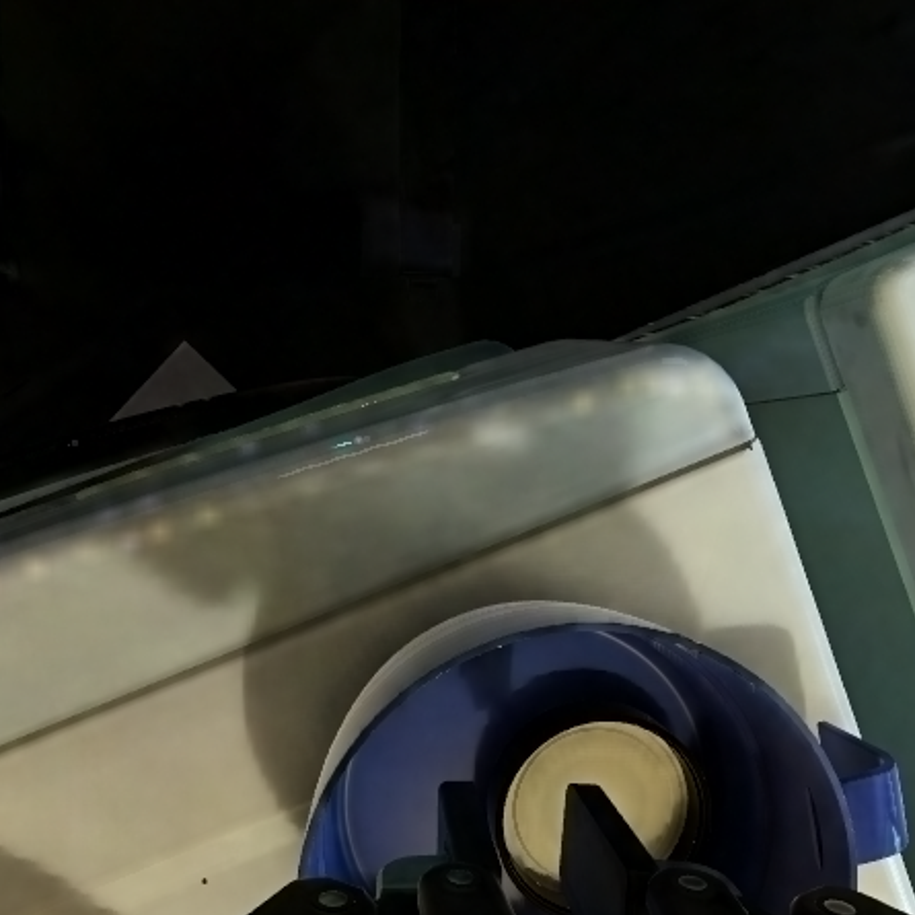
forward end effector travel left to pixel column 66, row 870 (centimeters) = 3.6
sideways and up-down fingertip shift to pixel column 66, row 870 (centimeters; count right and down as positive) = -10.1, 2.6
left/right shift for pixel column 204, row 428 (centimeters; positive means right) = -10.3
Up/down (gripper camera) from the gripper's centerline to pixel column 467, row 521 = up
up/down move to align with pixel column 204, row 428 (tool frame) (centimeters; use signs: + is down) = -8.3
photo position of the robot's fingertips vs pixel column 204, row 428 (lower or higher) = lower
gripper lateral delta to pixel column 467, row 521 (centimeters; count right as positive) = -0.5
